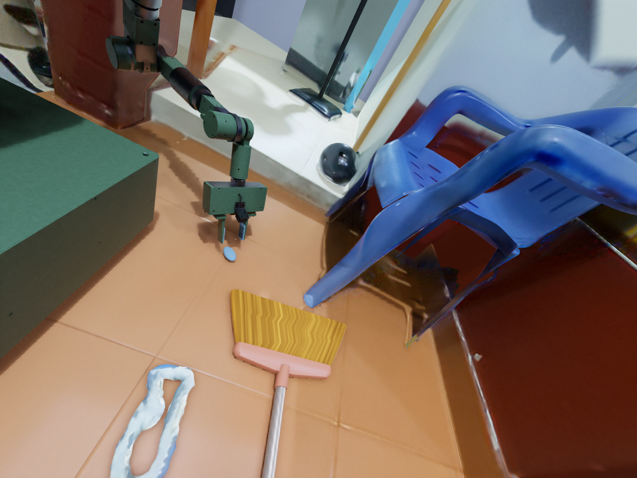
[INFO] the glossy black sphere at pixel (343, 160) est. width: 172 millimetres
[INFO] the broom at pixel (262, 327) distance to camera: 598 millimetres
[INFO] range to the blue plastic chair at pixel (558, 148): 383 millimetres
